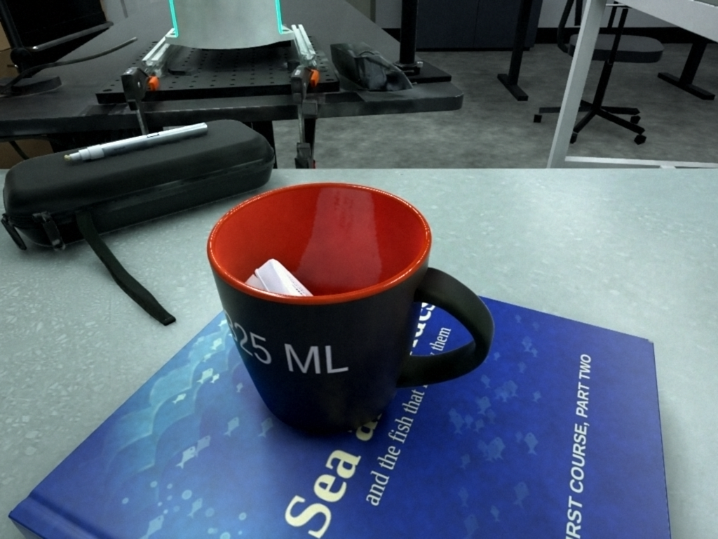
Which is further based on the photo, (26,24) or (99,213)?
(26,24)

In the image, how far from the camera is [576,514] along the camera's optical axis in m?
0.179

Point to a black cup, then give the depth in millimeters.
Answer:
(317, 234), 233 millimeters

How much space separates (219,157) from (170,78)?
10.67 inches

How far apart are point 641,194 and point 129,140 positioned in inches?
19.72

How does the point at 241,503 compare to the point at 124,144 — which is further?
the point at 124,144

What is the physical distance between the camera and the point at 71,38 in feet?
5.368

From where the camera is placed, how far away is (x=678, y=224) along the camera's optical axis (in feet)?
1.385

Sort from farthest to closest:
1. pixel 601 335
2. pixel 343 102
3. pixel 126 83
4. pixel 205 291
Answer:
pixel 343 102
pixel 126 83
pixel 205 291
pixel 601 335

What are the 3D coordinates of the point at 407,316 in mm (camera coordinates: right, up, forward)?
(19, -18, 177)

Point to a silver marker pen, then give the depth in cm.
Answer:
[177,134], 44.9 cm

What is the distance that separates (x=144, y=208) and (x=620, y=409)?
39.2 cm

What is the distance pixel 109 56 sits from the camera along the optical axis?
0.806 meters

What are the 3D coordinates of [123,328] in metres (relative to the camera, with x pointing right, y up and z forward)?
(-0.160, -0.040, 0.316)

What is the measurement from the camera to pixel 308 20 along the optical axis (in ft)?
3.765

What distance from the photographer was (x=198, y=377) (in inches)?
9.27

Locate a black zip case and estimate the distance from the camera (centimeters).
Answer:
[73, 210], 38.1 centimeters

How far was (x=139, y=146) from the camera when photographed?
0.433m

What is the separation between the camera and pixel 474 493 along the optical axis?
0.186 meters

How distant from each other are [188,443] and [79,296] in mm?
201
